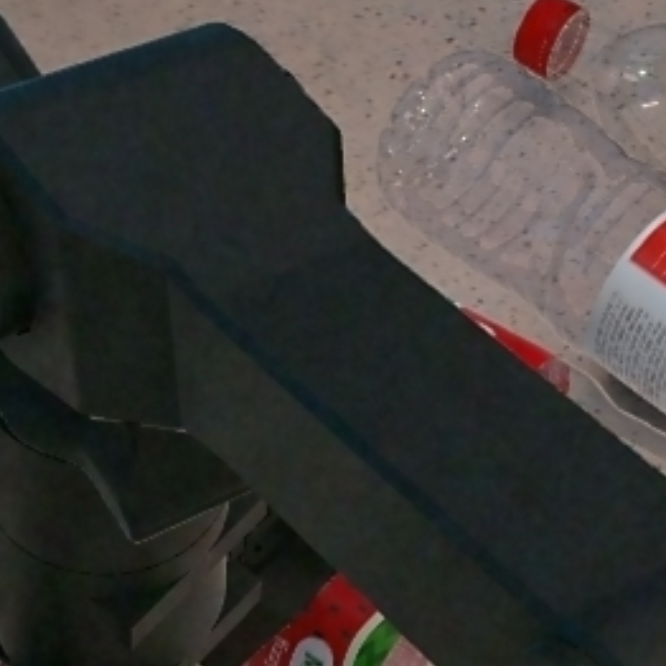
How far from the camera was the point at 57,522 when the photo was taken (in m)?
0.61

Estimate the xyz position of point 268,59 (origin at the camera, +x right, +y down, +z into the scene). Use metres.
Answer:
(-0.013, -0.054, 0.559)

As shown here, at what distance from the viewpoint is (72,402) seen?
547mm

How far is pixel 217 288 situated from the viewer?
1.668ft

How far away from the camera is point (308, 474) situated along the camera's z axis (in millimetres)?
488

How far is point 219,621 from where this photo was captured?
0.68m

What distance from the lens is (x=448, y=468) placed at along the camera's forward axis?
0.46 meters

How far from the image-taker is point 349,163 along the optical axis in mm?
1018

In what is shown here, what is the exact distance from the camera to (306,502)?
493mm

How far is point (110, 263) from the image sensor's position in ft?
1.71

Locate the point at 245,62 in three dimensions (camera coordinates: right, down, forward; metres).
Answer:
(-0.017, -0.053, 0.558)
